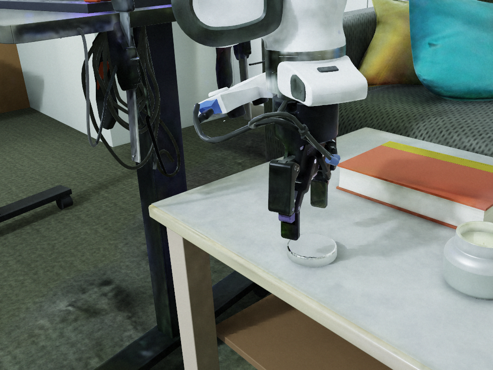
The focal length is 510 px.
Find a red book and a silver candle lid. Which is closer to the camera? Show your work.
Red book: pixel (435, 174), depth: about 76.1 cm
Silver candle lid: pixel (309, 256), depth: about 62.4 cm
Compare the depths: 62.4 < 76.1
Closer to the camera: silver candle lid
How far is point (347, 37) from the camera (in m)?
1.498
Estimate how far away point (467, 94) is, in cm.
128.1
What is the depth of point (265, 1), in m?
0.486
